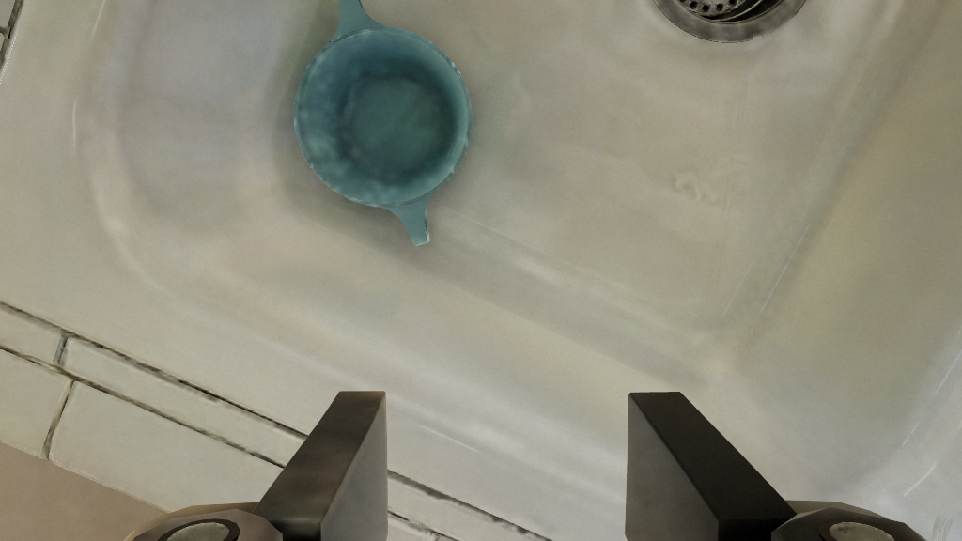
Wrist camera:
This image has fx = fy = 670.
Does the hand have to go higher or lower in its camera image to point at the teal cup at (399,142)?
Answer:
Up, in the image.
Figure out the distance from the fingertips to point (22,60).
Answer:
0.243 metres in a straight line.
camera to the teal cup at (399,142) distance pls
Answer:
That's 0.433 metres.
Along the approach axis only, how far from the fingertips to point (100,404)?
Answer:
Estimated 0.163 metres.
Sideways move to line up with the teal cup at (399,142), please.
Answer:
Close to 0.055 metres left.
In this image, how far are the gripper's fingertips from point (86,374)?
Answer:
My estimate: 0.229 metres.
In order to align with point (100,404), should the arm translate left or right?
Answer:
Left, as far as I can tell.
